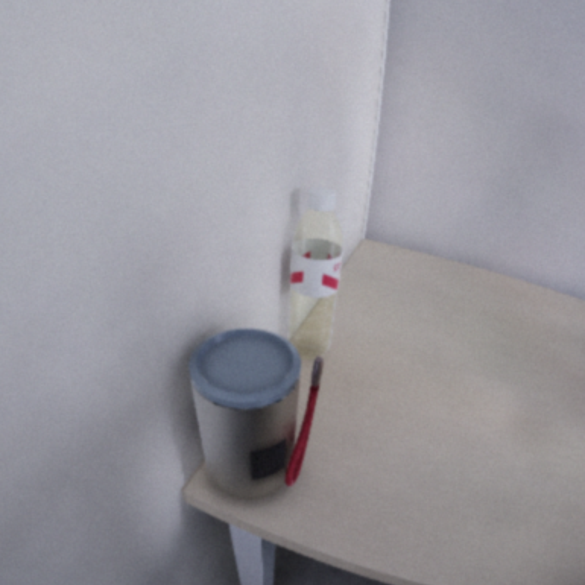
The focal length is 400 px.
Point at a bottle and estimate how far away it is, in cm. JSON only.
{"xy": [312, 242], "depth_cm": 42.9}
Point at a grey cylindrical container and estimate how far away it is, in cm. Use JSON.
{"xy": [260, 462], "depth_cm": 31.6}
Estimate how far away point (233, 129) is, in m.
0.284
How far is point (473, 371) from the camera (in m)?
0.522
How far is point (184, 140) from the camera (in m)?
0.236
